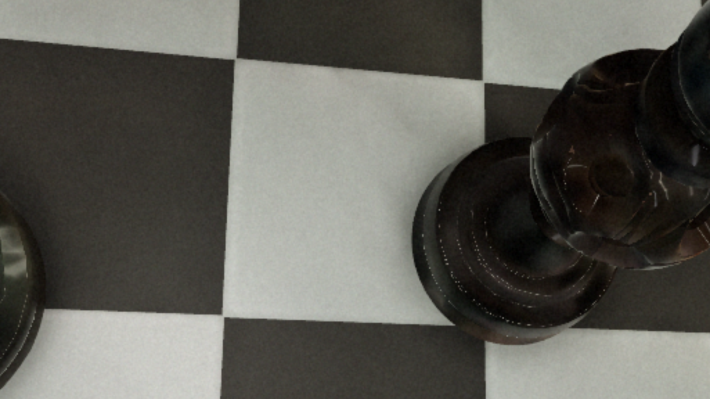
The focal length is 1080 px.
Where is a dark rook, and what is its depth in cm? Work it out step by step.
Position in the image: (581, 179)
Edges: (587, 63), (702, 251)
Apparent size = sqrt((702 - 587)^2 + (251 - 63)^2) = 220 px
Physical size: about 2.5 cm
Depth = focal length * physical size / apparent size = 1080 * 2.5 / 220 = 12.3 cm
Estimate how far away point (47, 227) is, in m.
0.153
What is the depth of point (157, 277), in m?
0.155
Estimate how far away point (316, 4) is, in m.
0.171
